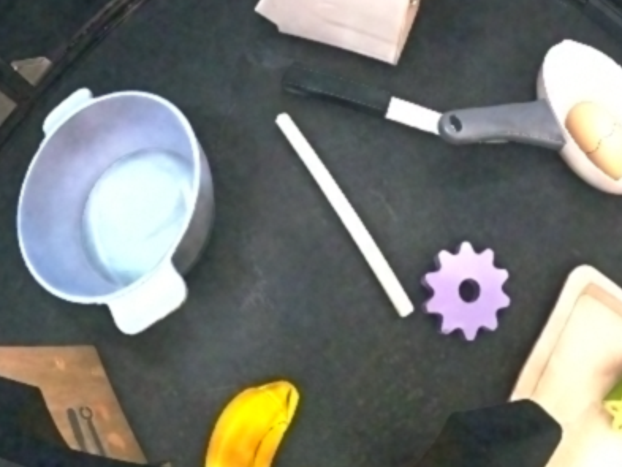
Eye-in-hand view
In this image, the depth of the toy banana at x=238, y=432 is roughly 14.8 centimeters.
The blue gray bowl at x=141, y=165 sits 21.9 centimeters from the camera.
The straight-line distance between the egg at x=610, y=152 and the spot at x=103, y=440 is 33.8 centimeters.
Seen from the camera, the egg at x=610, y=152 lies at a depth of 17.0 centimeters.
Checking the white frying pan at x=557, y=92 against the spot at x=103, y=440, the farther from the camera turns out to be the white frying pan at x=557, y=92.
Along the camera's viewing axis, the black utensil at x=293, y=78 is 21.9 centimeters out.
